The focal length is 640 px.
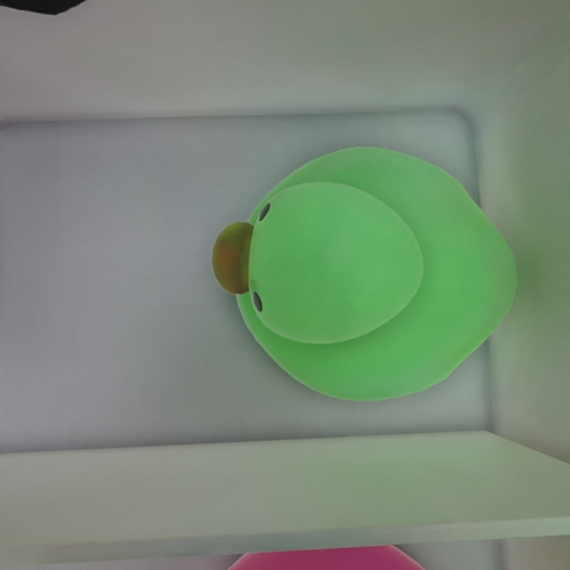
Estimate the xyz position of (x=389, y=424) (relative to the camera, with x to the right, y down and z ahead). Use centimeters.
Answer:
(2.2, 3.0, 13.6)

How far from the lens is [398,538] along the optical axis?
0.07 metres

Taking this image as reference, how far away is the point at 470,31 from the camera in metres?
0.10

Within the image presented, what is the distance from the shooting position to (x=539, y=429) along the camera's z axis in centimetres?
11.4

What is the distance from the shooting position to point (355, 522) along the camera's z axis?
69 mm

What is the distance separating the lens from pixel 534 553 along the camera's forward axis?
118 mm

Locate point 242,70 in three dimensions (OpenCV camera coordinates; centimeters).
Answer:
(-0.8, -4.0, 11.7)

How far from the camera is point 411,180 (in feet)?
0.38

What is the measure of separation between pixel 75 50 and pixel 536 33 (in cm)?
7.7

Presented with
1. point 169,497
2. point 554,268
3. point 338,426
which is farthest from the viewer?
point 338,426

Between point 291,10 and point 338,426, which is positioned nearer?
point 291,10

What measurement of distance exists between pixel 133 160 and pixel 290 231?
65 mm

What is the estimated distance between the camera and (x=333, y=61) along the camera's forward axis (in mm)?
114

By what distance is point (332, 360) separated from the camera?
115mm

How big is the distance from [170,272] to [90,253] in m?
0.02

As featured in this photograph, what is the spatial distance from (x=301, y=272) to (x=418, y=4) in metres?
0.04

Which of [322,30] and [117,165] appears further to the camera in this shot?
[117,165]

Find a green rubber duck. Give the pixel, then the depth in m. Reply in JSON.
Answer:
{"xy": [407, 285], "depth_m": 0.093}
